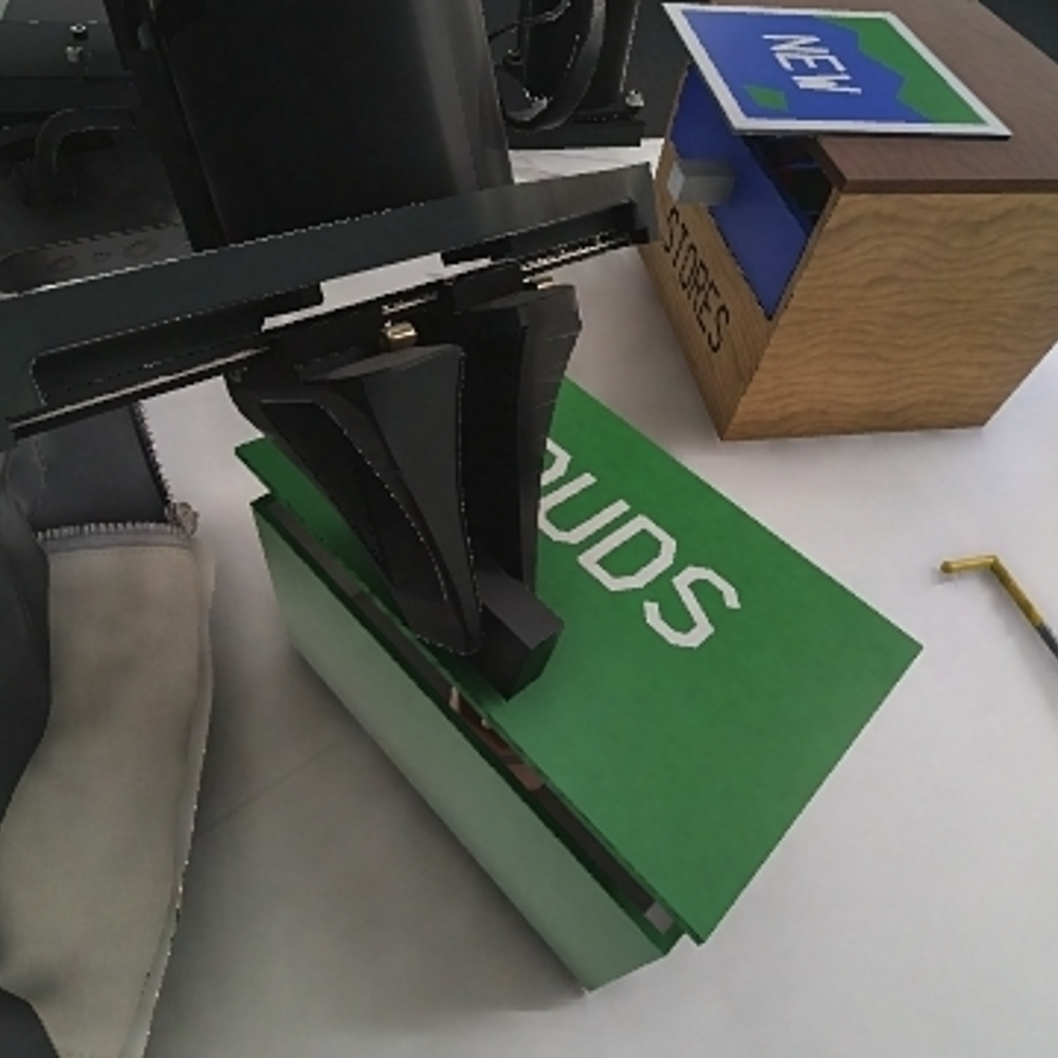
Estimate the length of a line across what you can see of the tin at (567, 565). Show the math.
True span ~ 13.9 cm
Endpoints: (407, 778), (658, 446)
Span in pixels = sqrt((658 - 407)**2 + (778 - 446)**2) = 416 px
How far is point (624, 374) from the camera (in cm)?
41.3
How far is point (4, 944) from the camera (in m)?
0.212
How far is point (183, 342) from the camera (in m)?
0.125
